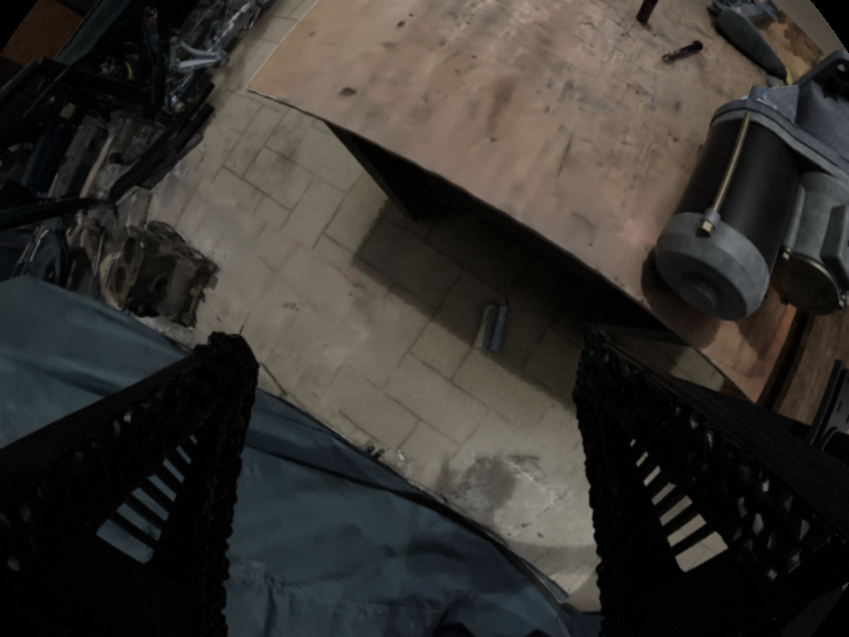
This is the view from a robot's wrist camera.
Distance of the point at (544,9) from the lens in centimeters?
23.6
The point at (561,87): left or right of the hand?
right
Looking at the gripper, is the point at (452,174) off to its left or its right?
right
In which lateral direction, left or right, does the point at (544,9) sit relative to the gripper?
right
